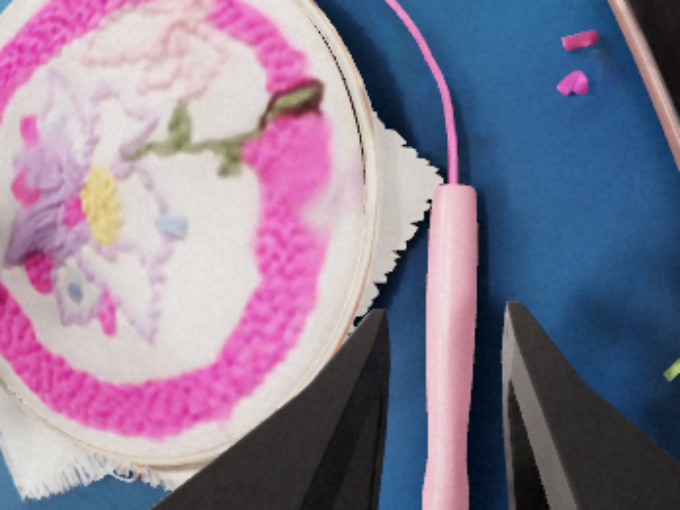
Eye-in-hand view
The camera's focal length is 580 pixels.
1. Which would the camera see as farther away: the pink punch needle located at column 438, row 509 or the surface at column 6, row 362?
The surface at column 6, row 362.
2. What depth would a depth sensor at the camera report for the embroidery hoop located at column 245, row 256?
15.7 cm.
3. Please give distance of the pink yarn strand located at column 428, row 55 from the pink punch needle located at column 438, row 509.
12.9 cm.
4. Let me know the depth of the pink yarn strand located at column 428, row 55.
16.2 cm.
5. The surface at column 133, row 350 is how far from the camera?
16.7 cm.
6. how far away is the embroidery hoop located at column 245, row 256 from the surface at column 6, row 362
9.8 cm.
